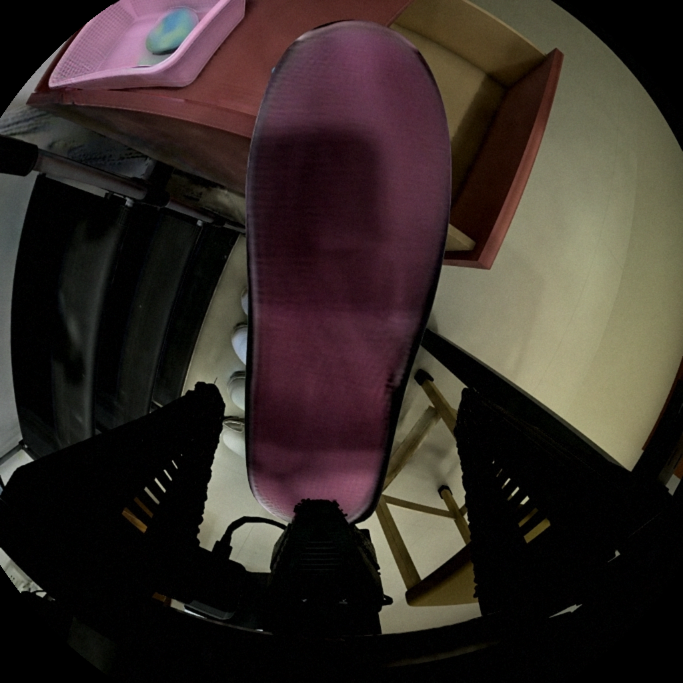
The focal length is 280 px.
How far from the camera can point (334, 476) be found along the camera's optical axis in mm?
114

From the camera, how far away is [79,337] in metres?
0.239

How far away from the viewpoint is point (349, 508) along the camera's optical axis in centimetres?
11.8

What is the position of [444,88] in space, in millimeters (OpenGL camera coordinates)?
(170, 417, -307)

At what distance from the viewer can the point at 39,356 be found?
0.240 metres

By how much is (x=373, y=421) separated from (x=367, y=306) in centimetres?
4.6

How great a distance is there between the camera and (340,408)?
0.109 meters

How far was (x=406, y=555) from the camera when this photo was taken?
0.415 metres

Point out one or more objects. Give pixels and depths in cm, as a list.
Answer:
- brown stool (445, 589): 30.0 cm
- pink insole (331, 198): 9.3 cm
- black shoe rack (103, 309): 23.4 cm

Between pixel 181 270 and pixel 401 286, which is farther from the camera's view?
pixel 181 270

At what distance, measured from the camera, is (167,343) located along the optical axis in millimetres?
609

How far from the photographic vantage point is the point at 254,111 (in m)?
0.174

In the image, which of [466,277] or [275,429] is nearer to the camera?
[275,429]

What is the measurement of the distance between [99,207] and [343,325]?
0.319 metres

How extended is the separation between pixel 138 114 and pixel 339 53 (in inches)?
7.69

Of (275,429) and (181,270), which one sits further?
(181,270)

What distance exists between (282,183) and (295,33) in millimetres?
246

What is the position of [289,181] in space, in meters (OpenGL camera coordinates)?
(-0.019, 0.059, -0.091)
